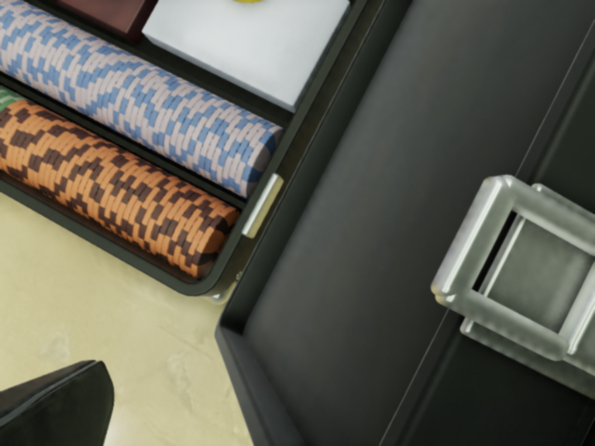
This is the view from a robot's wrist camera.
**Question:** Tell me the gap between the fingertips and the point at <381, 282>.
A: 3.9 cm
B: 7.7 cm
C: 2.0 cm
**Answer:** A

**Question:** By how much should the gripper move forward to bring its tips level with the point at <46, 255>?
A: 8.2 cm
B: 80.5 cm
C: 17.6 cm
D: 37.6 cm
**Answer:** C

**Question:** How far left or right of the fingertips is the point at <46, 255>?
A: right by 14.0 cm
B: left by 14.0 cm
**Answer:** B

**Question:** The point at <135, 43>, left or right of the fingertips, and how much?
A: right by 8.8 cm
B: left by 8.8 cm
**Answer:** B

